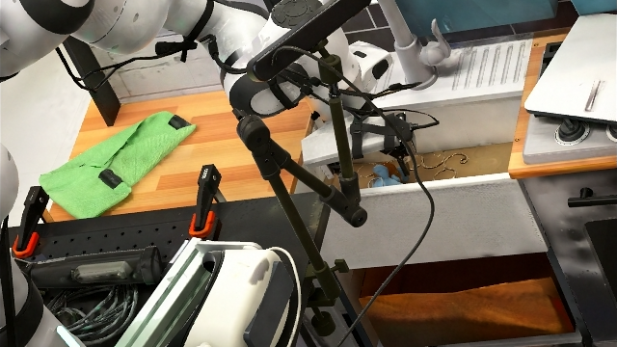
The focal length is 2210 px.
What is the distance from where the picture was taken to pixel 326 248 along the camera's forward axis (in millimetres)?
3174

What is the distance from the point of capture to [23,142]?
441.7cm

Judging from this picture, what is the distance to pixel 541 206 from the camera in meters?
3.031

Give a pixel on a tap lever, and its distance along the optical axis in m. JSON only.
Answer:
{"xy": [433, 54], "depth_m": 3.119}

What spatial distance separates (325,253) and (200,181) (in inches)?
14.16

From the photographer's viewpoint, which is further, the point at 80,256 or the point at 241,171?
the point at 241,171

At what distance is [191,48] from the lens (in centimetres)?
299.9

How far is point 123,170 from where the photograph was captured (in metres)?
3.272

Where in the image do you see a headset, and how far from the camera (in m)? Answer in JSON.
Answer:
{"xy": [231, 304], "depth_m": 2.615}

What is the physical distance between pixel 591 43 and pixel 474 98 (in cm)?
19.0

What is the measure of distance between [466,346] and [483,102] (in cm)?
39.4

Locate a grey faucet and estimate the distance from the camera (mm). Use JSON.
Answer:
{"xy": [388, 9], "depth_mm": 3080}

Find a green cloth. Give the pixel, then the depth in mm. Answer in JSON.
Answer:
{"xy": [120, 158], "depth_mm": 3297}

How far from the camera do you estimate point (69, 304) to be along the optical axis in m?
2.854

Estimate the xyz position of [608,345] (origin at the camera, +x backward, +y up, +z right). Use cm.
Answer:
(-321.2, -25.0, 43.7)

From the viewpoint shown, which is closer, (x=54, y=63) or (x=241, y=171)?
(x=241, y=171)

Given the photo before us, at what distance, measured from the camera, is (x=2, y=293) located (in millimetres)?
2479

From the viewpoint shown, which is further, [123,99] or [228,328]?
[123,99]

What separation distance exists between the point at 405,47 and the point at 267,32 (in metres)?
0.277

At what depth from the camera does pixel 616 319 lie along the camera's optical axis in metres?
3.170

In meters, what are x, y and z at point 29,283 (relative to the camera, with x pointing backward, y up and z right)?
(-2.603, -0.130, -0.329)
